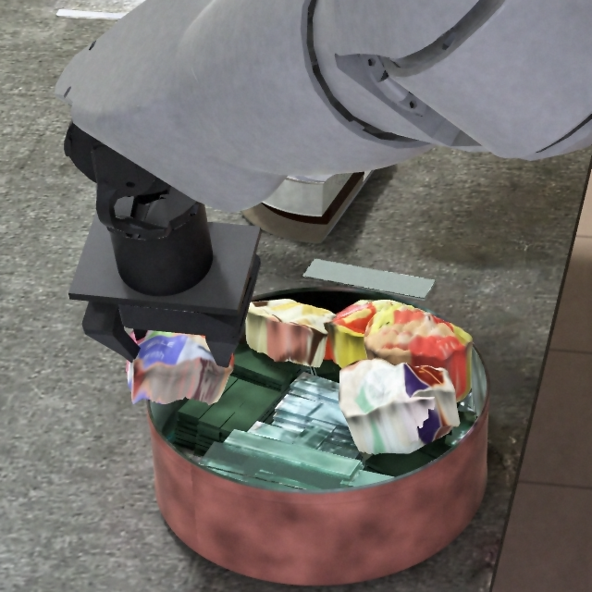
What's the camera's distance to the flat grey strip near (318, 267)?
About 5.7 feet.
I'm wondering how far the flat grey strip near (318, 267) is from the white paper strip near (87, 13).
About 1.6 feet.
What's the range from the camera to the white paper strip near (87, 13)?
About 6.9 feet.
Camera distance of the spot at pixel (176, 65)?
About 3.6 feet.
